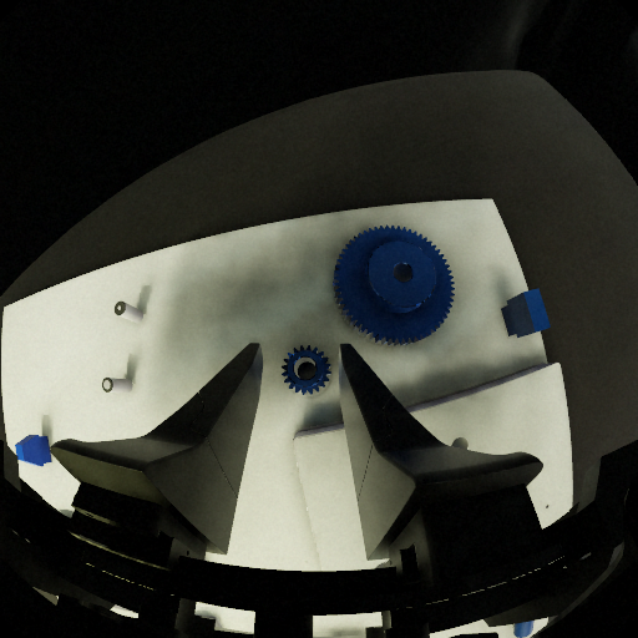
**The small blue block at column 29, row 452 is how far from the camera?
A. 11 centimetres
B. 21 centimetres
C. 6 centimetres**
A

**The blue rectangular block at column 521, row 309: less than 6 centimetres from camera?
A. Yes
B. No**
B

**What's the depth of the surface at column 535, row 173 in this frame?
A. 18 centimetres
B. 27 centimetres
C. 40 centimetres**
A

**How far does the camera sit from the surface at column 373, row 131?
A. 12 centimetres
B. 19 centimetres**
B

**So how far away from us is the surface at column 408, row 187 in this picture?
A. 17 centimetres
B. 12 centimetres**
A

**Could you estimate how far the surface at column 84, row 258 is from the camera?
A. 8 centimetres
B. 16 centimetres**
B

